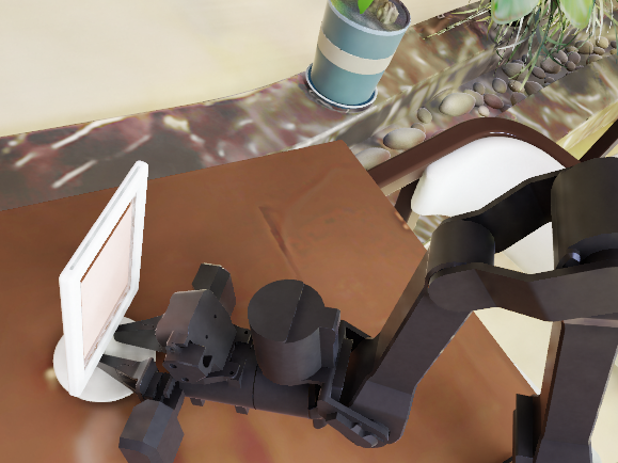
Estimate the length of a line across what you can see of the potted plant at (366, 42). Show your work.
Real size ~ 21.6 cm
Opposite edges: (320, 29), (395, 50)
Size in the image = sqrt((395 - 320)**2 + (50 - 29)**2) = 78 px
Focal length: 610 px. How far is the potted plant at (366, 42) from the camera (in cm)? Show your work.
Depth = focal length * real size / size in the image = 610 * 21.6 / 78 = 168.9 cm
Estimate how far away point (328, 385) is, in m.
0.464
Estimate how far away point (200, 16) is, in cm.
222.9
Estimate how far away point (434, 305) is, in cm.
37.7
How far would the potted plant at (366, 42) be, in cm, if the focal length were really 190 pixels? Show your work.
Depth = focal length * real size / size in the image = 190 * 21.6 / 78 = 52.6 cm
